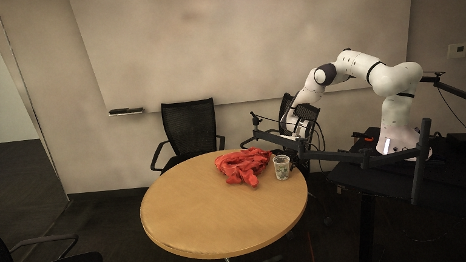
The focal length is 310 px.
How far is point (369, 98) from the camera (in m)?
2.516
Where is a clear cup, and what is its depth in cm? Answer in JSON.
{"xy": [278, 160], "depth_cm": 176.2}
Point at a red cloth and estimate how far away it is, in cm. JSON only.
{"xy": [252, 161], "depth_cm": 182.9}
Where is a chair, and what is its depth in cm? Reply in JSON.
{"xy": [188, 136], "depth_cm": 264.5}
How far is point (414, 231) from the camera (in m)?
2.197
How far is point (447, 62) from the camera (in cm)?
235.5
